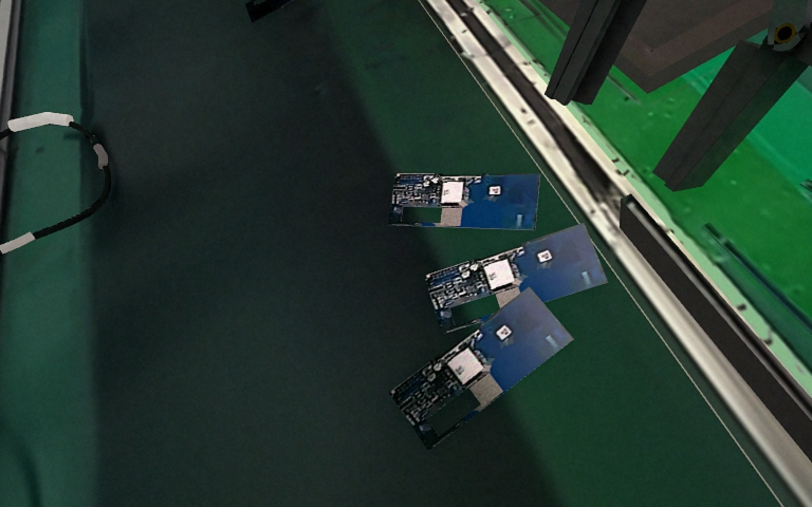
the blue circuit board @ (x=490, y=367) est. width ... 3.6 cm
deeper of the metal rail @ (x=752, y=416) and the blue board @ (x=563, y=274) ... The blue board
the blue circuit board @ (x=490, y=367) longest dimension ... 9.8 cm
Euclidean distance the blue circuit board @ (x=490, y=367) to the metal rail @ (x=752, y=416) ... 12.3 cm
